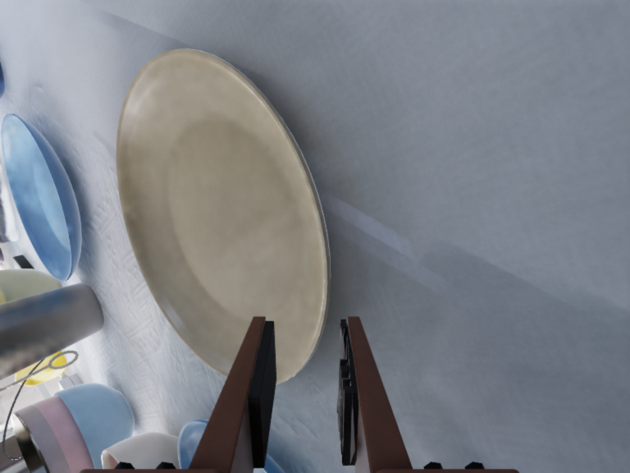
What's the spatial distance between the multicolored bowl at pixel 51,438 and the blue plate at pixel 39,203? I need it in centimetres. Approx. 28.8 centimetres
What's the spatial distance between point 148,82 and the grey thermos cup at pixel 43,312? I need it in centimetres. Approx. 33.5 centimetres
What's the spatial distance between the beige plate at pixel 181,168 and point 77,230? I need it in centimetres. Approx. 22.2 centimetres
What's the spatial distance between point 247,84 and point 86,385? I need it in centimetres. Approx. 49.0 centimetres
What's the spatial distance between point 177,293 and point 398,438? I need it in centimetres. Approx. 23.5 centimetres
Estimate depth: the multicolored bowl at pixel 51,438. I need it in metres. Approx. 0.411 metres
